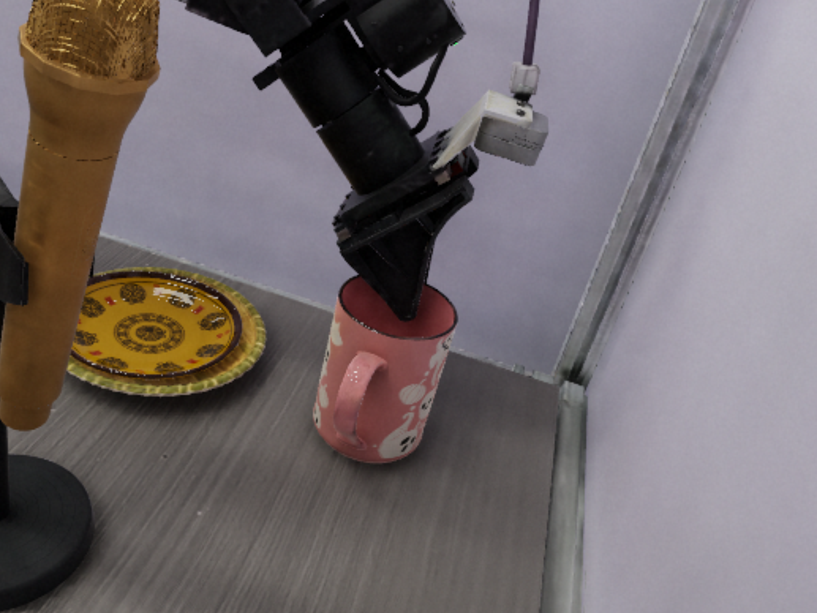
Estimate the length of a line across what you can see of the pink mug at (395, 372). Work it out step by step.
True size: about 8.5 cm
Endpoints: (324, 357), (439, 382)
Apparent size = sqrt((439 - 324)^2 + (382 - 357)^2) = 118 px
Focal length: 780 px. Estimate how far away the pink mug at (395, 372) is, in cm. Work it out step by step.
Depth = focal length * true size / apparent size = 780 * 8.5 / 118 = 56.2 cm
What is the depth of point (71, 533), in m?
0.46
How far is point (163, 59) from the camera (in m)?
0.79
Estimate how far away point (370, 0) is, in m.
0.49
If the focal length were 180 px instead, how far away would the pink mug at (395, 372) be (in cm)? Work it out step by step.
Depth = focal length * true size / apparent size = 180 * 8.5 / 118 = 13.0 cm
